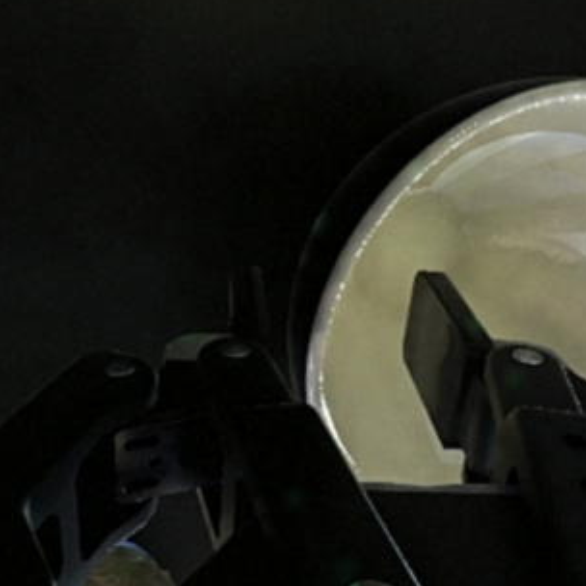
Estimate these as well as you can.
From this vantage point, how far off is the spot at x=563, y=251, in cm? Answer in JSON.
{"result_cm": 22.7}
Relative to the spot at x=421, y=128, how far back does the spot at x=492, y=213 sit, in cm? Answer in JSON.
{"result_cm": 6.8}
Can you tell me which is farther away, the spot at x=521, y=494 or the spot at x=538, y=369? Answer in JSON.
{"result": "spot at x=538, y=369"}
